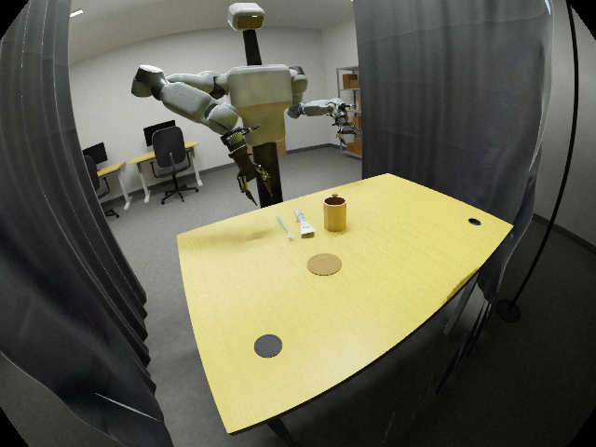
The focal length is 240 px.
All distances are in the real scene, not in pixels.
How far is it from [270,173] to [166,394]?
1319mm

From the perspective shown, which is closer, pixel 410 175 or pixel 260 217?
pixel 260 217

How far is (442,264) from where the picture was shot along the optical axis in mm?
623

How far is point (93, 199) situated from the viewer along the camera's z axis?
3.662 ft

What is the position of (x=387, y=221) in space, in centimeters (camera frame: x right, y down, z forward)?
(34.2, -0.9, 87.5)

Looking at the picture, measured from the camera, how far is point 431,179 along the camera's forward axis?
1652mm

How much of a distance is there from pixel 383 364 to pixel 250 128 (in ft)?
4.045

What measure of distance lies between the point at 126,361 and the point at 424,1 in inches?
107.92

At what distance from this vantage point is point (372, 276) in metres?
0.625

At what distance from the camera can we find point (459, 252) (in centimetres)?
65.8

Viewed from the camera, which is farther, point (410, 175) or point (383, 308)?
point (410, 175)

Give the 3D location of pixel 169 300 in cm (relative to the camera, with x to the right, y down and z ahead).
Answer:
(-96.0, 57.6, 156.8)

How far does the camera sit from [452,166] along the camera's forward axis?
55.24 inches

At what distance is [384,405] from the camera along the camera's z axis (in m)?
0.850

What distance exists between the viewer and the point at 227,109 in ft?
2.154

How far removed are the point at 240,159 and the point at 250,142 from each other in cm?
37.4

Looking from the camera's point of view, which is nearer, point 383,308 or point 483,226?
point 383,308
